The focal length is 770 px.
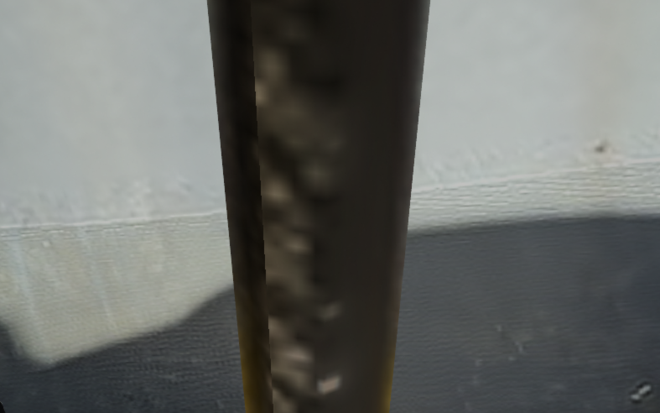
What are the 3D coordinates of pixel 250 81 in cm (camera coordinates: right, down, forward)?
(-0.4, -0.6, 3.9)

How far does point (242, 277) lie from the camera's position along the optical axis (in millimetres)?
50

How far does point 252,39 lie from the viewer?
0.122 ft

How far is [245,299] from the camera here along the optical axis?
0.167 ft

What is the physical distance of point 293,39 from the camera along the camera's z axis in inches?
1.44

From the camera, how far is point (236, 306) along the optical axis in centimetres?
5.3

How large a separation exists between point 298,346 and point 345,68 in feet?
0.068

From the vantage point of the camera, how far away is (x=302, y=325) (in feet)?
0.161

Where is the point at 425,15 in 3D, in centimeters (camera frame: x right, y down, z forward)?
(0.5, -1.0, 4.0)

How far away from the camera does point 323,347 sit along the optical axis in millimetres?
50

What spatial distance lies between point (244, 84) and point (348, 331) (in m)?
0.019

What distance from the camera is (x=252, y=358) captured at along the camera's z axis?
54mm

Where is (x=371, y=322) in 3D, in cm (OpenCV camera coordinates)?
(0.3, 0.8, 5.1)

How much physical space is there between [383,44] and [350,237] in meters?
0.012

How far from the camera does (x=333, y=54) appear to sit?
0.037 m
